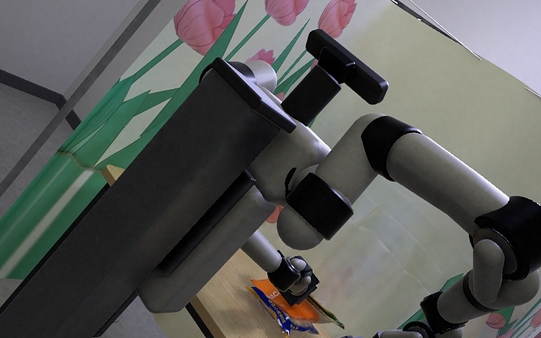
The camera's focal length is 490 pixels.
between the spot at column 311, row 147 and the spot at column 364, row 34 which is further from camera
spot at column 364, row 34
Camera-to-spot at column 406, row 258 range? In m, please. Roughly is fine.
1.6
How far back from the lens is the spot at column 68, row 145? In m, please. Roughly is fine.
1.3
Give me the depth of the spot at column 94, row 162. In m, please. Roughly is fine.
1.4
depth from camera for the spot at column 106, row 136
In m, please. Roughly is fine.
1.4
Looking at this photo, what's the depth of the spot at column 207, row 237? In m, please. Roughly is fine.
0.8
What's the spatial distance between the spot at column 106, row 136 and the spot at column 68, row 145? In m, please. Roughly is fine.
0.1
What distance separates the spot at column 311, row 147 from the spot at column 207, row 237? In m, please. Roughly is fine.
0.2
